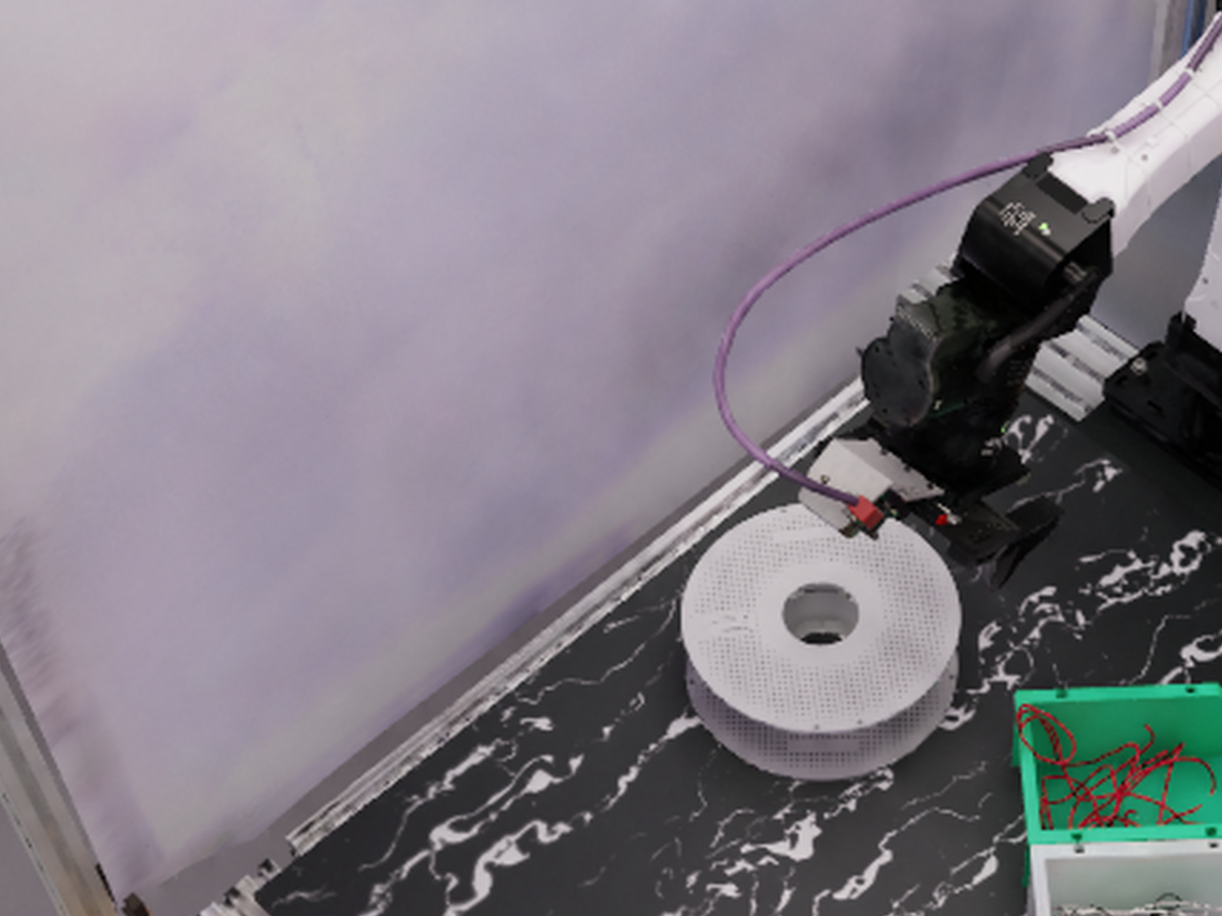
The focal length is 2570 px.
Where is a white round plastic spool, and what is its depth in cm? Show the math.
Position in the image: (880, 651)
Edges: (683, 642), (957, 642)
Apparent size = 957 − 683 = 274 px
Real size ≈ 19.4 cm
Distance from the camera = focal length × real size / apparent size = 2570 × 19.4 / 274 = 182.0 cm
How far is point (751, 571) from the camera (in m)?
1.861
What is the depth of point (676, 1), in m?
1.622
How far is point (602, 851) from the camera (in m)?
1.799
